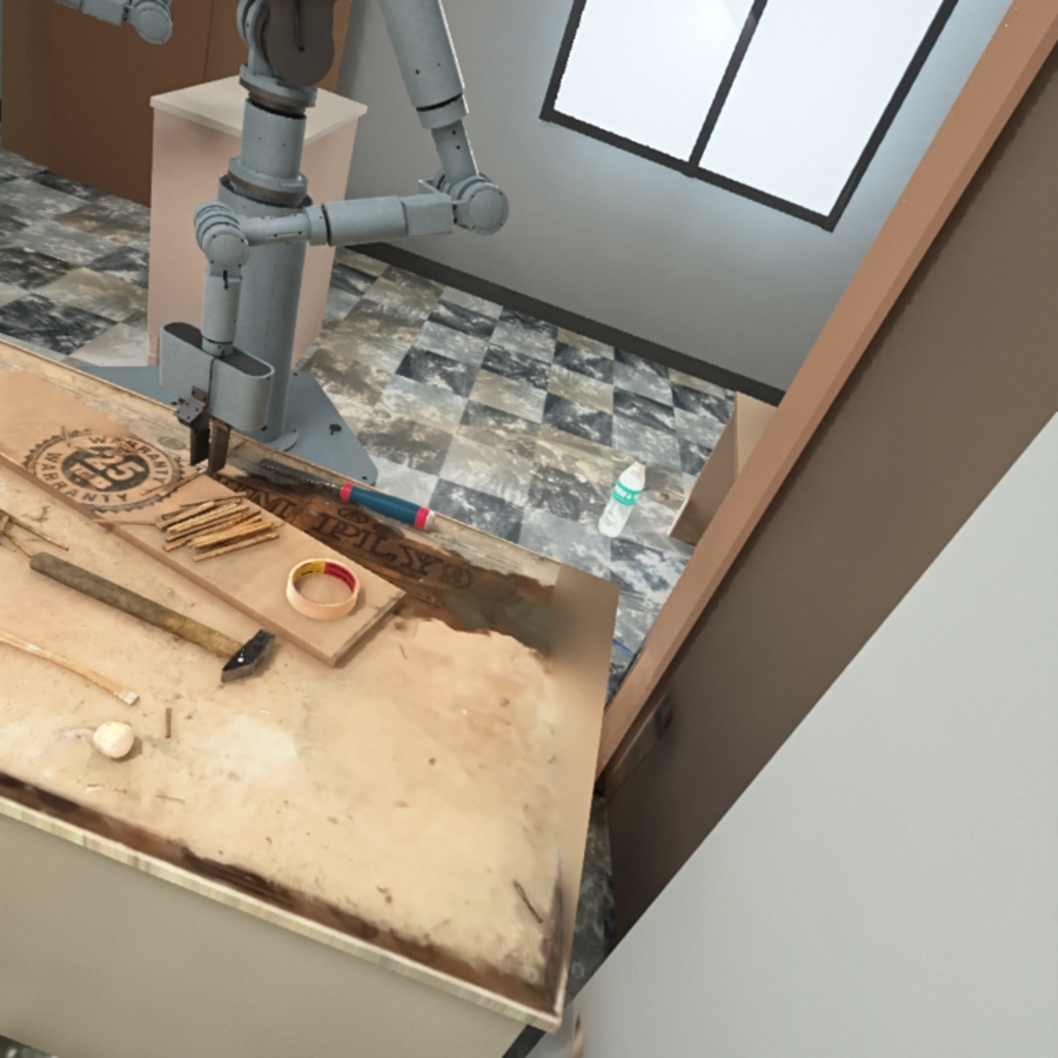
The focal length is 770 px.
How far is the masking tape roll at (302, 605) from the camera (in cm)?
100.4
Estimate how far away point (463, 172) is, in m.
1.050
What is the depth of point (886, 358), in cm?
105.7
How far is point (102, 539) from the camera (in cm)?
96.4
